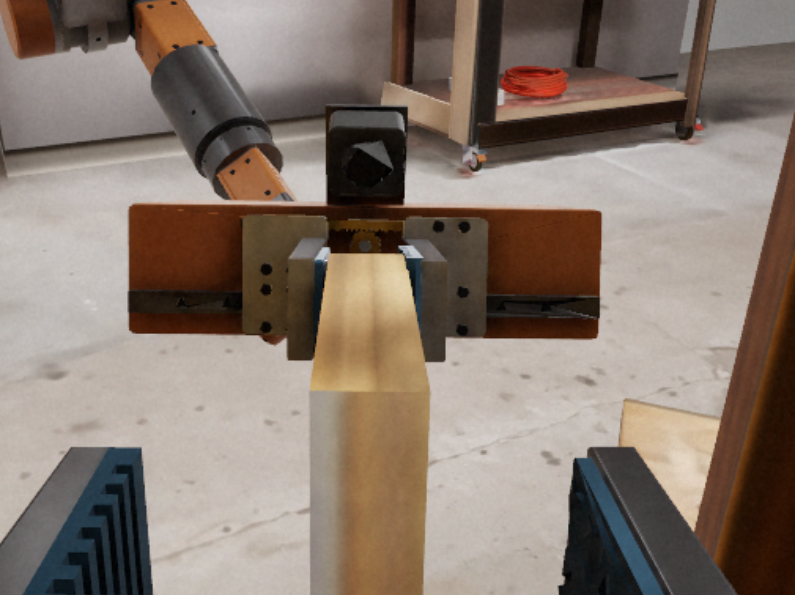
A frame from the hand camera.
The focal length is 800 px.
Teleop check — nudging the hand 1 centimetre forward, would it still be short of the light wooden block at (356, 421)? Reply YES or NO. YES
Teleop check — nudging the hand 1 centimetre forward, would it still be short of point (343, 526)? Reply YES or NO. YES
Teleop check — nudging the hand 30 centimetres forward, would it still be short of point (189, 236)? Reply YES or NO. NO
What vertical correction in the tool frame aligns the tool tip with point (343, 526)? 1.5 centimetres down
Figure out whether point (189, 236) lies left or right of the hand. Left
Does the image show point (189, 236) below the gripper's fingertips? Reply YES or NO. NO
